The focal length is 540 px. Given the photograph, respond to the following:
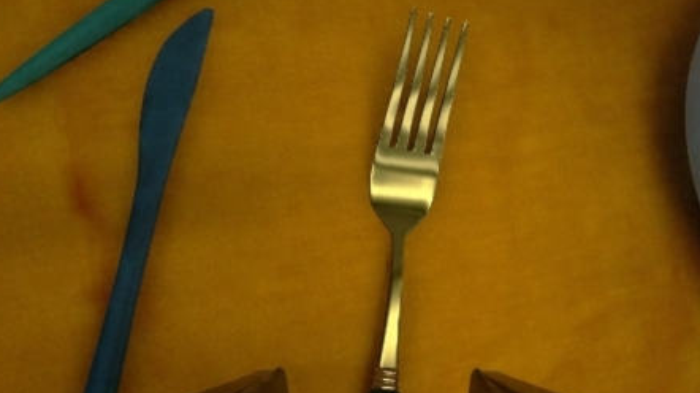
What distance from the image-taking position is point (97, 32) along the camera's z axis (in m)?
0.181

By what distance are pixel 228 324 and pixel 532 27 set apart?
0.528 feet

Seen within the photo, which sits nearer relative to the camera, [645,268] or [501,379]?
[501,379]

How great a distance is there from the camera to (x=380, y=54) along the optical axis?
8.00 inches

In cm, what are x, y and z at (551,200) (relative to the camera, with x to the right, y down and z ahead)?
(7.6, 0.2, 20.1)

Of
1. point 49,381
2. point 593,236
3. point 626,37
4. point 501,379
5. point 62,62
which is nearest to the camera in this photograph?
point 501,379

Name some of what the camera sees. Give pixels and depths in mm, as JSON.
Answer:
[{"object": "blue knife", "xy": [190, 38], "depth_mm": 189}]

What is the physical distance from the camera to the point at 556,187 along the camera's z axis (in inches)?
7.96

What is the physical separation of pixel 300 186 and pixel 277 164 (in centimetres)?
1.0

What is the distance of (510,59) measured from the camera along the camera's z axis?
21.3 cm

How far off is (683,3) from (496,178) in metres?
0.124

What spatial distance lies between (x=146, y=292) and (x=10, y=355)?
0.131 ft

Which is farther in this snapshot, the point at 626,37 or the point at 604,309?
the point at 626,37

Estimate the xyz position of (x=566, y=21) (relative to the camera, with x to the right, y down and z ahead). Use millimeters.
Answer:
(88, -70, 222)

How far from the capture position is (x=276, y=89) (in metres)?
0.194

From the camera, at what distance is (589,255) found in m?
0.198

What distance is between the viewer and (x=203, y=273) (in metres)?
0.173

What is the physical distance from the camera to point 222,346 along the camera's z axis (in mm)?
168
